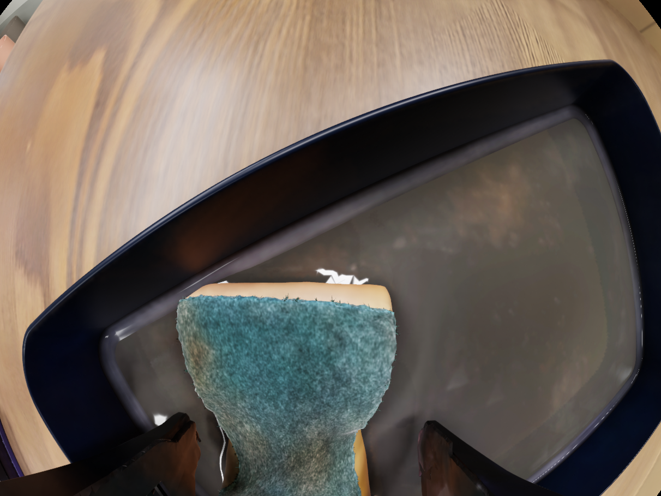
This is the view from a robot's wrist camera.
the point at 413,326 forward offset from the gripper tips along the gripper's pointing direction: 1.7cm
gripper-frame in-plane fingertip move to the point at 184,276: Left by 3.7cm, up by 4.9cm
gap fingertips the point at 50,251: 14.3cm
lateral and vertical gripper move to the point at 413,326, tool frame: Right by 3.4cm, up by 3.2cm
